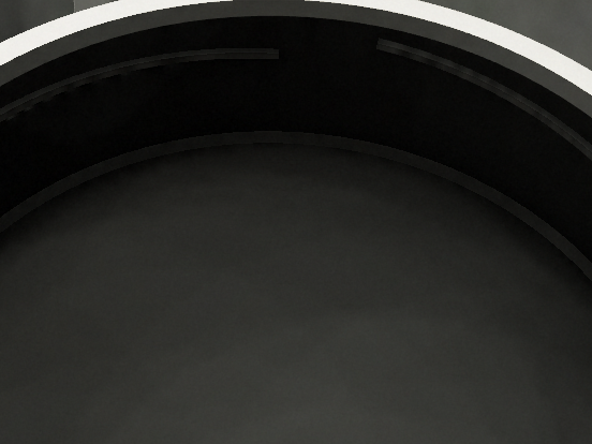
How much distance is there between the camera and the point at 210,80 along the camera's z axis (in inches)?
4.45

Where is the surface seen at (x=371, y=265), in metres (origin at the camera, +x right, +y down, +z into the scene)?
(0.007, 0.004, 0.110)

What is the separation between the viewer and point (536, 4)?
3.678ft

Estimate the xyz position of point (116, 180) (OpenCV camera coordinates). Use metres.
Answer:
(-0.017, -0.004, 0.115)

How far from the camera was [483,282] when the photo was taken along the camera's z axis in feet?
0.357

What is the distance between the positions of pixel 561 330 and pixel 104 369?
3.9 centimetres

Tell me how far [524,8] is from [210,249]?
41.74 inches

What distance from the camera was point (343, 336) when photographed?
104 millimetres

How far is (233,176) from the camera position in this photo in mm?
116

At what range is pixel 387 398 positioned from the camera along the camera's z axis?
100mm

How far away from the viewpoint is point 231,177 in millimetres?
116

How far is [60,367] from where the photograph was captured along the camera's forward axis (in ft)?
0.332

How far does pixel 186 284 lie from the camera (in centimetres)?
10.7

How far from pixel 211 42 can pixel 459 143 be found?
0.081 ft

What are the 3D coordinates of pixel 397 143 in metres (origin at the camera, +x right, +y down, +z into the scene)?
(0.010, -0.008, 0.117)

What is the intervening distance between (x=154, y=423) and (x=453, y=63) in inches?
1.58
